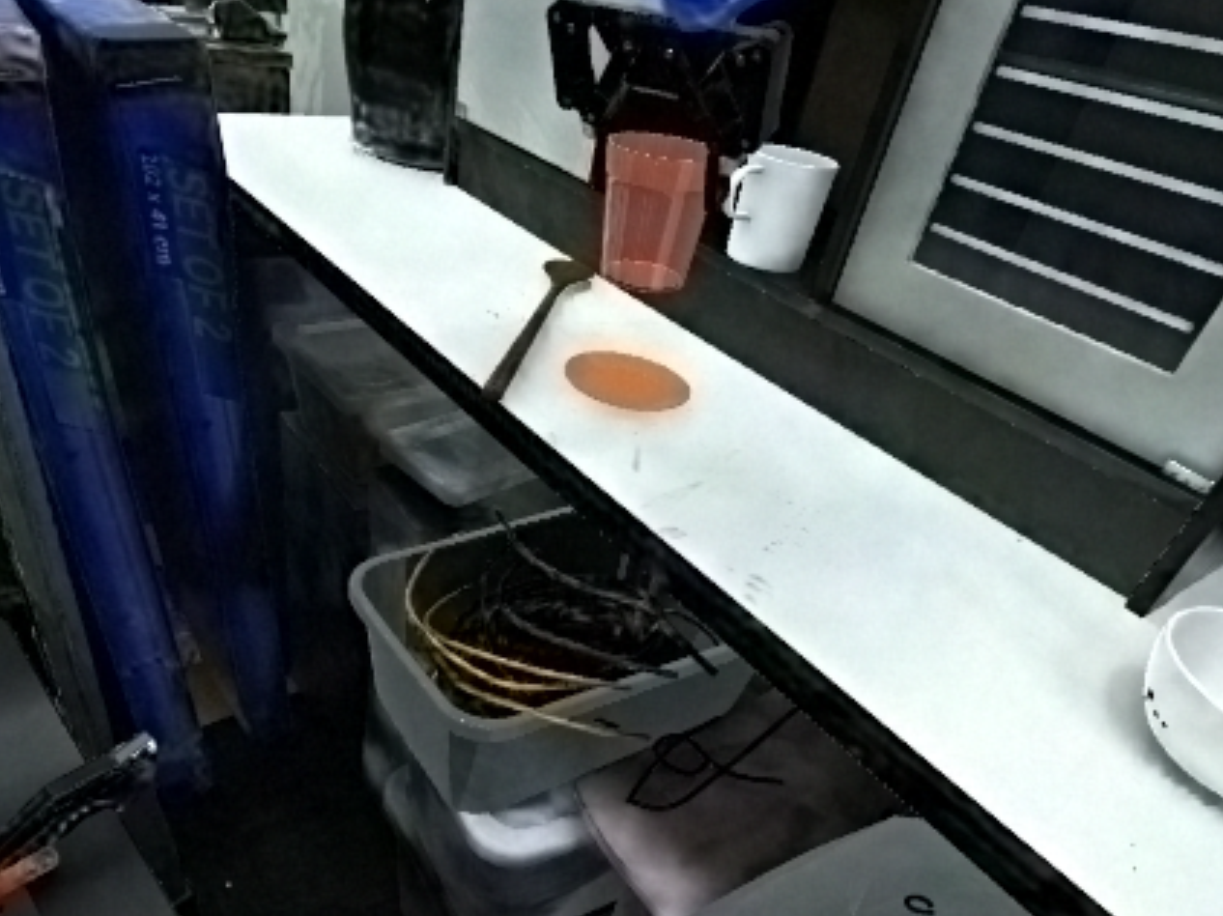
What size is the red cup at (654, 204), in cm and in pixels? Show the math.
Real size: about 10.8 cm
Endpoints: (650, 292), (658, 133)
Size in pixels = sqrt((658 - 650)^2 + (292 - 133)^2) = 159 px
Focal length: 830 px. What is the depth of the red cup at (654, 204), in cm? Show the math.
Depth = focal length * real size / size in pixels = 830 * 10.8 / 159 = 56.4 cm
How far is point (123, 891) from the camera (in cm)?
36.3
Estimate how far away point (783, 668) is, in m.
0.45
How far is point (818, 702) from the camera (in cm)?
43.2
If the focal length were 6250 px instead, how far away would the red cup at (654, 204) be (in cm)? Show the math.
Depth = focal length * real size / size in pixels = 6250 * 10.8 / 159 = 424.5 cm
